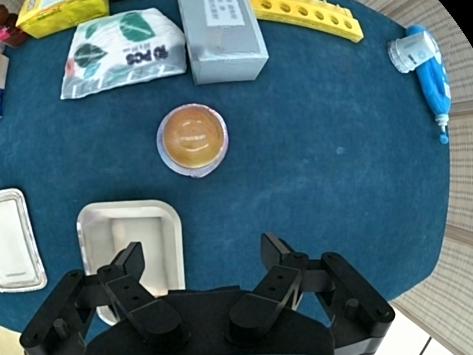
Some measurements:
Up or down, and how much, to bring the fingers in line with the yellow rack located at column 313, row 9 in the wrist camera picture? Use a full sentence. Answer: In the gripper frame, the vertical correction needed to align with the yellow rack located at column 313, row 9 is 323 mm up.
In this wrist-cam shot, is the yellow rack located at column 313, row 9 on the left or the right side of the fingers? Use a full sentence. Answer: To bring the tool in line with the yellow rack located at column 313, row 9, nudge it right.
Relative to my gripper, is the grey box located at column 211, row 38 on the left or the right? Use a full sentence. Answer: In the photo, the grey box located at column 211, row 38 is found to the right of the gripper.
38 mm forward along the gripper axis — would that still leave it short of the beige lid located at column 21, row 272? Answer: Yes.
In gripper-forward terms, how far away is the orange dome located at column 205, row 138 from the tips? Use a full sentence. Answer: For the fingertips to be even with the orange dome located at column 205, row 138, the arm must advance 70 mm.
Is the surface at column 253, row 133 inside 400 mm of the manipulator's finger tips? Answer: Yes.
The beige lid located at column 21, row 272, relative to the gripper: left side or right side? Use a full sentence. Answer: Relative to the end effector, the beige lid located at column 21, row 272 falls on the left.
Does the surface at column 342, row 200 appear on the left or right relative to the tool tip? Use a full sentence. Answer: With respect to the fingers, the surface at column 342, row 200 is located on the right.
